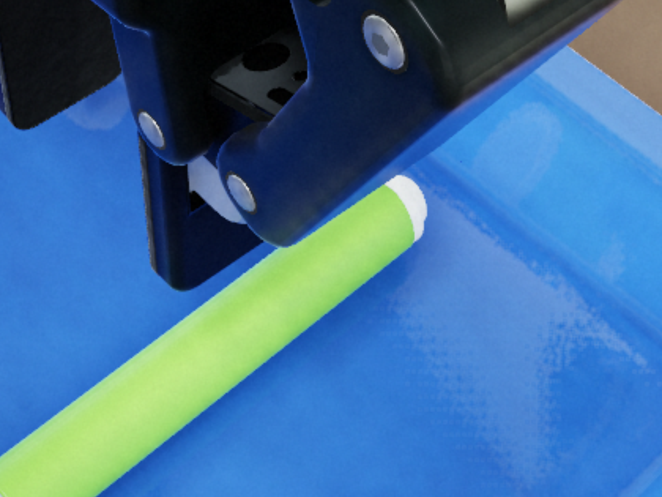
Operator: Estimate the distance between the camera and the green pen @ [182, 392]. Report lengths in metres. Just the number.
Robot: 0.265
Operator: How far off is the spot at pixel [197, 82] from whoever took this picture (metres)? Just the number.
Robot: 0.179
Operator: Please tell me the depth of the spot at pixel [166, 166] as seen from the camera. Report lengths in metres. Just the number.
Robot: 0.199
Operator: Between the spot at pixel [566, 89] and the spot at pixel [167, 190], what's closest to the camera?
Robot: spot at pixel [167, 190]
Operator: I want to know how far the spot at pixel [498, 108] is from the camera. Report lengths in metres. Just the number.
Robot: 0.304
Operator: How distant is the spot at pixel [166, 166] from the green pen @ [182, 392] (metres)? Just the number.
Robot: 0.075
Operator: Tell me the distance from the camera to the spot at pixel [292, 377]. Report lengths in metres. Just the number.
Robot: 0.283
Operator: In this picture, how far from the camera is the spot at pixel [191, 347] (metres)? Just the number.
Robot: 0.267
